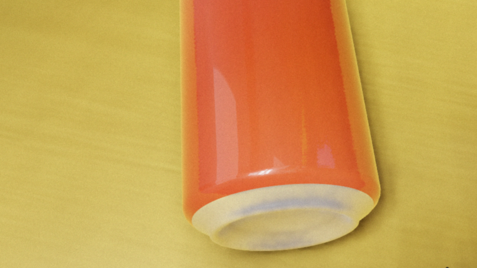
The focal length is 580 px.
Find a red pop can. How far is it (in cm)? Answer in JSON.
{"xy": [267, 156], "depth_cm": 16.5}
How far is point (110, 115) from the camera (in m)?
0.240
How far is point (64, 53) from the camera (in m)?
0.254
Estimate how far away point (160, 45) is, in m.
0.258
